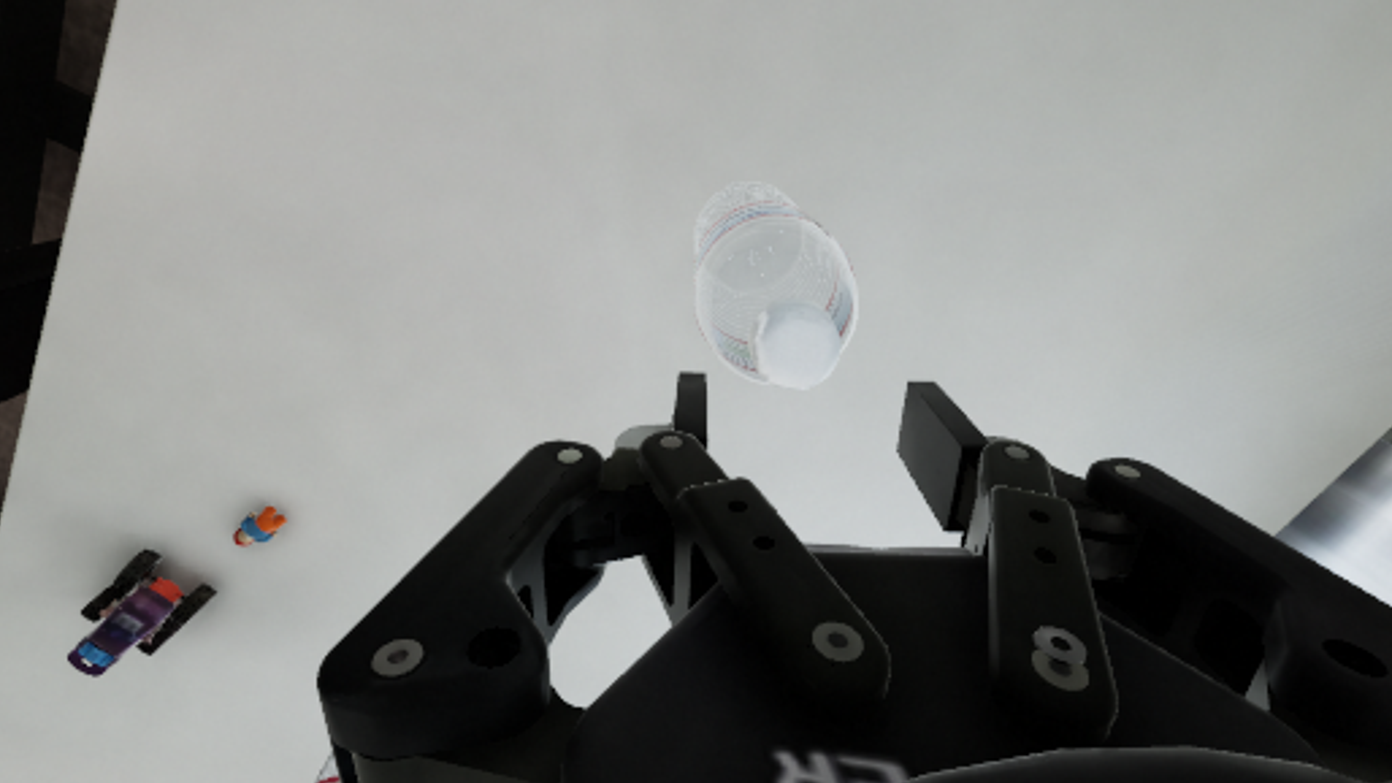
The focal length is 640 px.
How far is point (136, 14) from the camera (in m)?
0.323
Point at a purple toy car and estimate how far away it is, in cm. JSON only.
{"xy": [125, 613], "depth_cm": 41.0}
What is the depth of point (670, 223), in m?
0.372
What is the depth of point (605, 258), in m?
0.379
